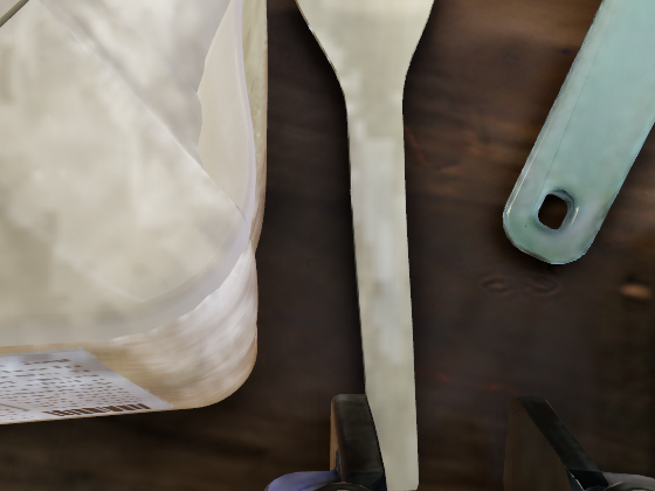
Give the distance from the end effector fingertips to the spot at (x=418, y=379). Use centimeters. around 2.3 centimeters
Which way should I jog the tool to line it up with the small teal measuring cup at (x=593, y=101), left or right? right
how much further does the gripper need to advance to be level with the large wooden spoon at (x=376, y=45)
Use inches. around 2.2 inches
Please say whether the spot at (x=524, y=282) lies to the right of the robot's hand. yes
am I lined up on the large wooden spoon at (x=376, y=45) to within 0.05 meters no
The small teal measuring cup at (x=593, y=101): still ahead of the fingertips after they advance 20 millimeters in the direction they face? yes
